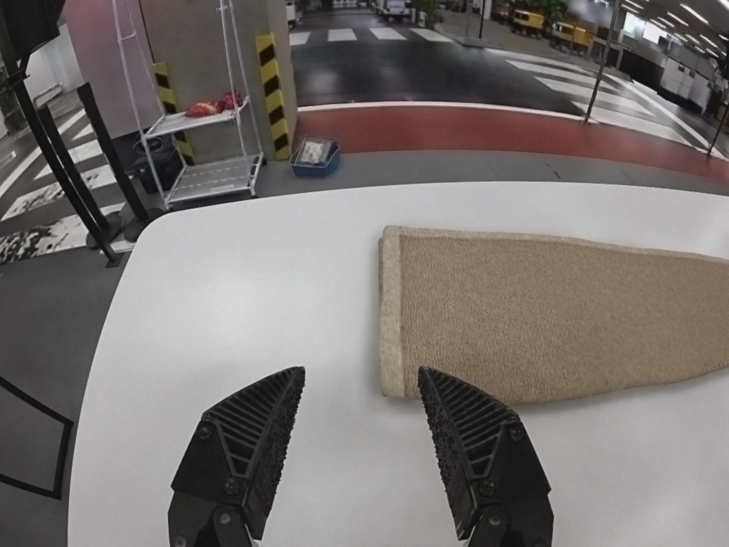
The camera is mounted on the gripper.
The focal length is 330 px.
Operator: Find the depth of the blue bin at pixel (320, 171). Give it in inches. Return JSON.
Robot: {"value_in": 68.7}
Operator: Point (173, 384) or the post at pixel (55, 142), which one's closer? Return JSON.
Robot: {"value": "point (173, 384)"}
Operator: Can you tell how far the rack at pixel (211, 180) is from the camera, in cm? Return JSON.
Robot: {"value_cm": 168.5}
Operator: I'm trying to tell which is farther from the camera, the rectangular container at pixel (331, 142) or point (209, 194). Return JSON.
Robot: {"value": "rectangular container at pixel (331, 142)"}
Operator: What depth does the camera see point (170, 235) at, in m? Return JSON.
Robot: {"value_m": 0.314}
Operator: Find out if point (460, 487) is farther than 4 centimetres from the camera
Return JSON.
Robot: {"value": true}
